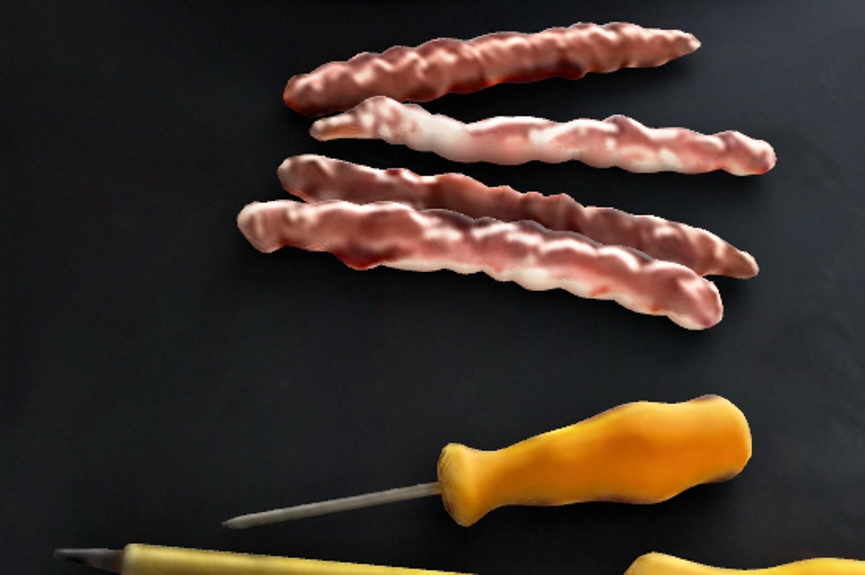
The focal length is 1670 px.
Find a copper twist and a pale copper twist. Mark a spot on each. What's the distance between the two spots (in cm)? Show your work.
Copper twist: pixel (573, 58), depth ≈ 50.1 cm
Pale copper twist: pixel (508, 145), depth ≈ 47.6 cm
Difference in the image plane ≈ 3.4 cm
Depth difference = 50.1 - 47.6 = 2.5 cm
Distance = √(difference in the image plane² + depth difference²) = √(3.4² + 2.5²) = 4.2 cm
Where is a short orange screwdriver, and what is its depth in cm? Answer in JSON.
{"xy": [601, 470], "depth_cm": 39.3}
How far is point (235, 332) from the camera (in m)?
0.438
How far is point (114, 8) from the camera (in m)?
0.525
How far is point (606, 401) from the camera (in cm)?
42.8
